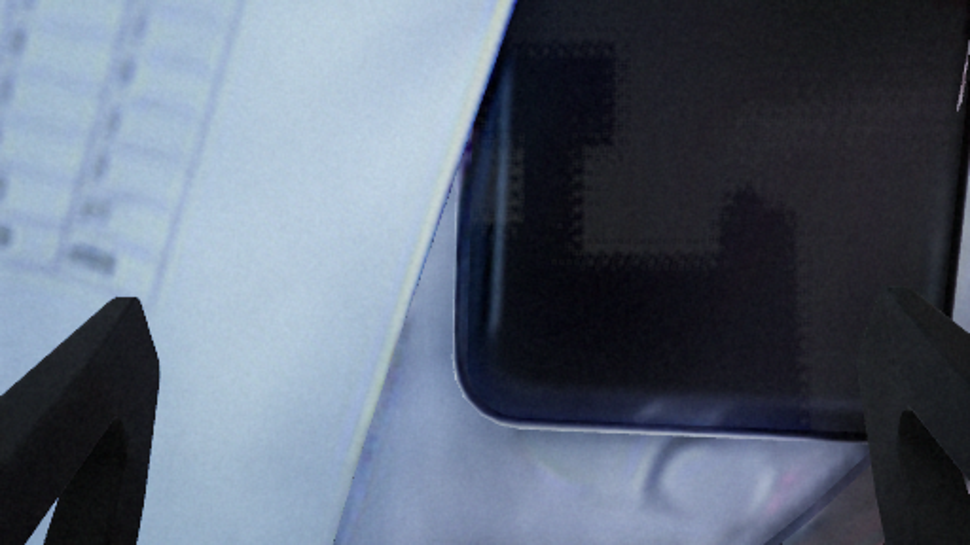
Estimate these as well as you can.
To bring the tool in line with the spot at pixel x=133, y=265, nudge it left.
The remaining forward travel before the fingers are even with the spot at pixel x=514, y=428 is 2.8 cm.
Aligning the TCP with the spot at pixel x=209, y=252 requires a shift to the left.
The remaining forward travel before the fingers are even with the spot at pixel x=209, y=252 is 4.4 cm.
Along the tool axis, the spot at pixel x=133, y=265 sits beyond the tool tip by 4.5 cm.
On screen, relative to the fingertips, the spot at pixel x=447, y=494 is lower.
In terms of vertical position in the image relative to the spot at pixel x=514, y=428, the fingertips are further up.
